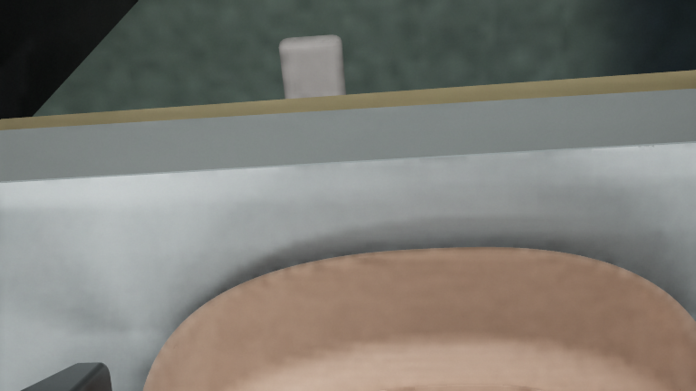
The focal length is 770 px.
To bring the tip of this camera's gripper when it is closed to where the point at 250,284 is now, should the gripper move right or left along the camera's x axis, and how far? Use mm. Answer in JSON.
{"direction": "left", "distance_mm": 22}

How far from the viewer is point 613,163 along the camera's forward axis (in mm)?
104

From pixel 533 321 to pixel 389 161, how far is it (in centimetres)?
3.0

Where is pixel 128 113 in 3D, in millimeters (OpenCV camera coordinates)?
(-40, -15, 141)

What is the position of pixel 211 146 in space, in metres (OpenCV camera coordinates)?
(-0.020, -0.007, 0.112)

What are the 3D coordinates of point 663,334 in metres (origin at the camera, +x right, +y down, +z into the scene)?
(0.038, 0.017, 0.093)

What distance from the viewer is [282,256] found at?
0.112 meters

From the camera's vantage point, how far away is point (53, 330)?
0.118 metres

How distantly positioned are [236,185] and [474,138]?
34 millimetres

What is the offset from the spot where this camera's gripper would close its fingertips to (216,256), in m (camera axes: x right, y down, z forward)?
(-0.029, -0.019, 0.003)

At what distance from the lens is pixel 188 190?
0.350 feet

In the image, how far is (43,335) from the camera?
4.68 inches

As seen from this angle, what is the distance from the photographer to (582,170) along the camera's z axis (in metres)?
0.105

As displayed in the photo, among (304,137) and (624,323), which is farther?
(304,137)

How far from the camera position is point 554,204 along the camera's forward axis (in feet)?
0.353

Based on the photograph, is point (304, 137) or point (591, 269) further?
point (304, 137)

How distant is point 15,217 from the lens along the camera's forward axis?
0.109 m

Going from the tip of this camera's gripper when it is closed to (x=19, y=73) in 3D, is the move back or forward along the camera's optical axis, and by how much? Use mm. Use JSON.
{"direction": "forward", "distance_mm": 331}

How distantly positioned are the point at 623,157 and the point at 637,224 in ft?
0.037

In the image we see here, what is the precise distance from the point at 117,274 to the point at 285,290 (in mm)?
34

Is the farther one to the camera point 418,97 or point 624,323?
point 418,97

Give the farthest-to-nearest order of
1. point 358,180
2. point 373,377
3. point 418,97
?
point 418,97 > point 358,180 > point 373,377

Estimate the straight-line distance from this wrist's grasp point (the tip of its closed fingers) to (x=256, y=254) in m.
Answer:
0.030

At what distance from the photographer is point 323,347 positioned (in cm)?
8.6

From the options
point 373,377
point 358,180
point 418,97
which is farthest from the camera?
point 418,97
